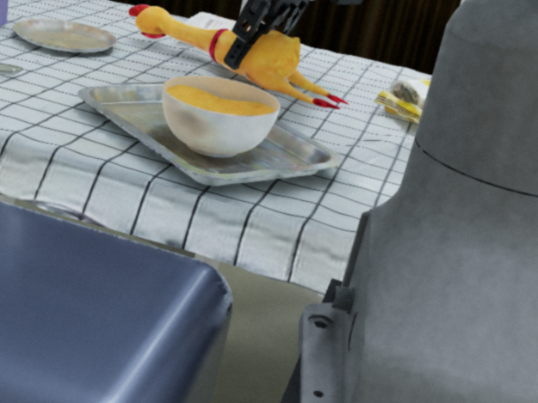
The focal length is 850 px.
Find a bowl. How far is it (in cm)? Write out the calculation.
Location: (192, 119)
Opposite edges: (163, 108), (271, 126)
Size in the image = √((271 - 163)² + (126 - 108)²) = 109 px
Physical size ≈ 10.3 cm
Distance from the camera = focal length · physical size / size in the image = 850 · 10.3 / 109 = 80.3 cm
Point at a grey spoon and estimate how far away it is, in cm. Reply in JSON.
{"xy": [15, 69], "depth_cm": 94.9}
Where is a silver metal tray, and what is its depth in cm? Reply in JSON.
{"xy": [289, 153], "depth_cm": 86.1}
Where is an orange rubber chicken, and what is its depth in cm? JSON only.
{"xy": [274, 62], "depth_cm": 106.8}
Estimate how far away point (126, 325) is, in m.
0.469
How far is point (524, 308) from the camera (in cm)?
42.4
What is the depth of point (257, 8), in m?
1.024
